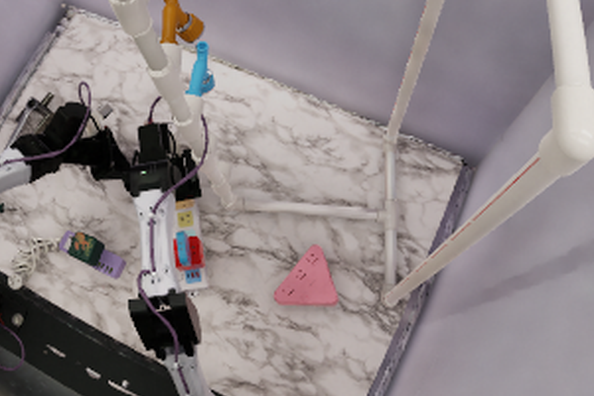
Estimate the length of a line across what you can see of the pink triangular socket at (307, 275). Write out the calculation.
Physical span ≈ 12.3 cm
Edges: (306, 305), (308, 248)
Span in pixels = sqrt((308 - 306)^2 + (305 - 248)^2) = 57 px
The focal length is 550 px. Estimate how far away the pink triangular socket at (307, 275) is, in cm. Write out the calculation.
Distance = focal length * physical span / span in pixels = 550 * 12.3 / 57 = 118.7 cm
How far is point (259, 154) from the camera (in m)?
1.276
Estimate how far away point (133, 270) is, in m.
1.197
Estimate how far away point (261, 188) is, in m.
1.255
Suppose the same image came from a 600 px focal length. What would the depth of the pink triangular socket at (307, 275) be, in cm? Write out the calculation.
Distance = focal length * physical span / span in pixels = 600 * 12.3 / 57 = 129.5 cm
